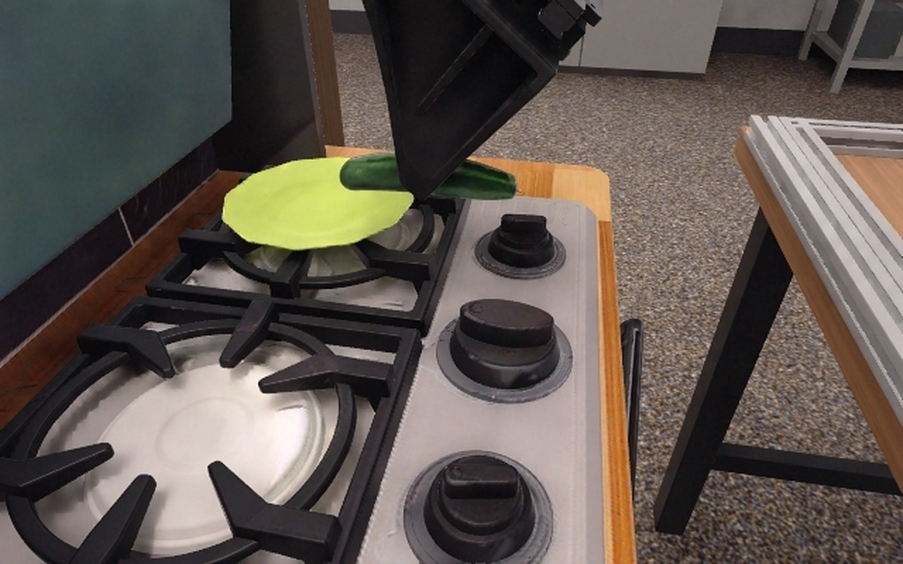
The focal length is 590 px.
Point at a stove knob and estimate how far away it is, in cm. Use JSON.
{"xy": [524, 244], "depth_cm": 30.3}
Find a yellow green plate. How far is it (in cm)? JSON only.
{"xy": [275, 202], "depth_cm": 31.8}
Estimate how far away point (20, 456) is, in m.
0.20
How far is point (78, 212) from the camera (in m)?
0.26
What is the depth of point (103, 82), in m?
0.26
